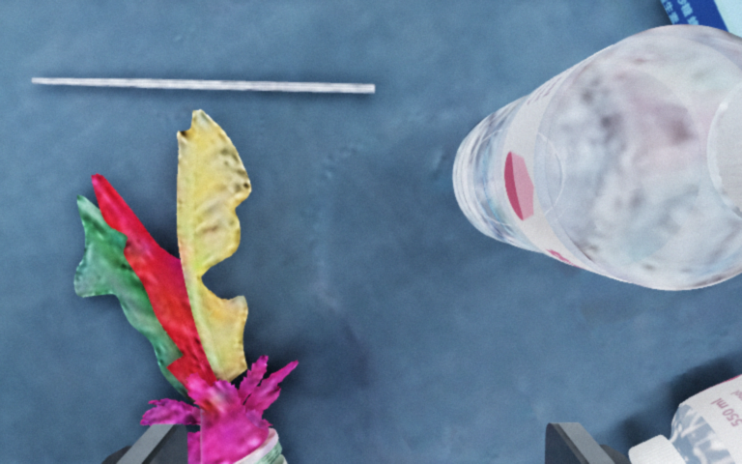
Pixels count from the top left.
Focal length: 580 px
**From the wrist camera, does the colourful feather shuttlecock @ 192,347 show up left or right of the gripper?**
Left.

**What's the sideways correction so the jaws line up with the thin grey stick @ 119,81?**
Left by 12.8cm.

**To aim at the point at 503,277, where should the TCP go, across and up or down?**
Right by 7.0cm and up by 1.7cm.

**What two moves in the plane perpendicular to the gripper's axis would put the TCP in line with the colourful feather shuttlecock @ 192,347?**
Left by 8.8cm and down by 1.4cm.

